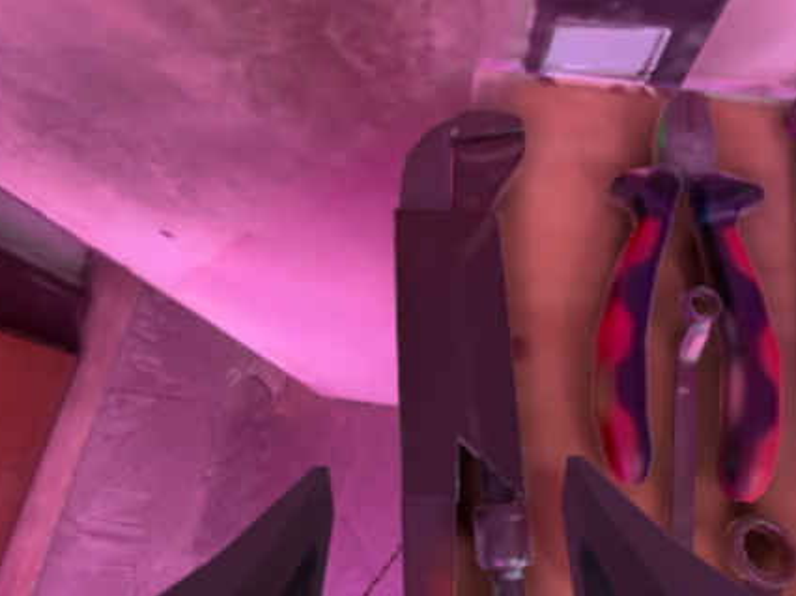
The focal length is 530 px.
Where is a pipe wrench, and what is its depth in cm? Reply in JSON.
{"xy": [441, 245], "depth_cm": 18.3}
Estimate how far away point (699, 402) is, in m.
0.182
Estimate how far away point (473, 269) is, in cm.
18.0
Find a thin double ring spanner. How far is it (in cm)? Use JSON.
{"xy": [696, 327], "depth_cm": 17.7}
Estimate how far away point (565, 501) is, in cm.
10.9
